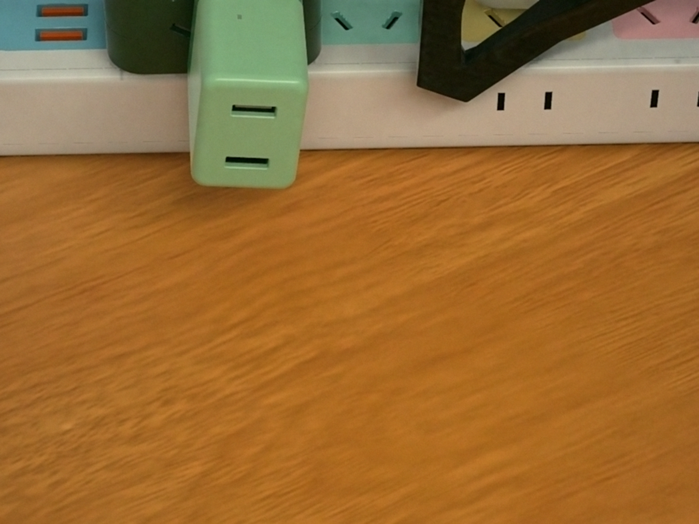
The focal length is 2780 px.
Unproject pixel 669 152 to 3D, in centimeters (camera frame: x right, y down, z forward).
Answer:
(8.7, -3.0, 75.9)

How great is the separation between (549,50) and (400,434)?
0.402ft

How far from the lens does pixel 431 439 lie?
0.683 meters

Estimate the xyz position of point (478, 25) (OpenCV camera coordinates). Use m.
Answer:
(0.035, -0.064, 0.751)

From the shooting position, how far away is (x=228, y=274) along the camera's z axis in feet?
2.373

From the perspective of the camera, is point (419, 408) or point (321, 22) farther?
point (321, 22)

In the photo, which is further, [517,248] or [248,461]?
[517,248]

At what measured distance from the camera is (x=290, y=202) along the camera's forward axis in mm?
743

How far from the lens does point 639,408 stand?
2.267ft

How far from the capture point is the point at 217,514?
665mm

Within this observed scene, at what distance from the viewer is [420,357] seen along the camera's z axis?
703mm

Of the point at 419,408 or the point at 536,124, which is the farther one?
the point at 536,124

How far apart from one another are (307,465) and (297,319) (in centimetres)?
5.0

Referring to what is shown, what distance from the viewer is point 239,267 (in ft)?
2.380

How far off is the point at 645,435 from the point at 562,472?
0.080ft

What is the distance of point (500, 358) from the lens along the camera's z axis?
2.306 ft

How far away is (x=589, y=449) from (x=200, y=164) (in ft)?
0.393

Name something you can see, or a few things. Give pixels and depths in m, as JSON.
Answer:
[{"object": "light green plug", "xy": [226, 68], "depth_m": 0.677}]
